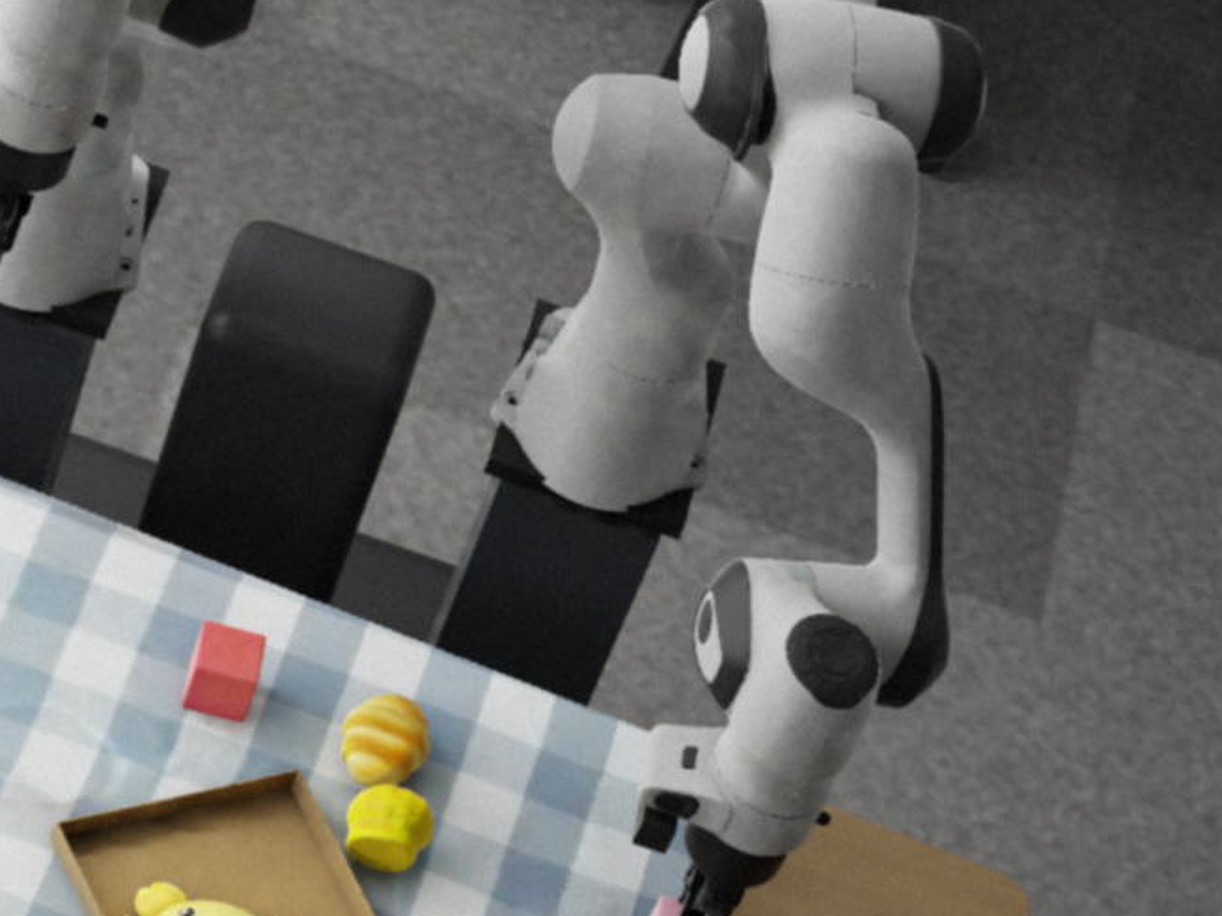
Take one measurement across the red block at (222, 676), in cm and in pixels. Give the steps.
Real size: about 6.9 cm
Edges: (212, 716), (235, 629)
Apparent size = sqrt((235 - 212)^2 + (716 - 629)^2) = 90 px
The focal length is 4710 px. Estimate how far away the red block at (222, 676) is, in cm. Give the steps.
Distance from the camera = focal length * real size / apparent size = 4710 * 6.9 / 90 = 361.1 cm
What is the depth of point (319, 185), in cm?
514.0
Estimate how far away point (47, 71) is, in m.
3.262
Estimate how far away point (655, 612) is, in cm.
484.5
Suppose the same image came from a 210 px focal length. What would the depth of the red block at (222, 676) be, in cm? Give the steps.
Distance from the camera = focal length * real size / apparent size = 210 * 6.9 / 90 = 16.1 cm
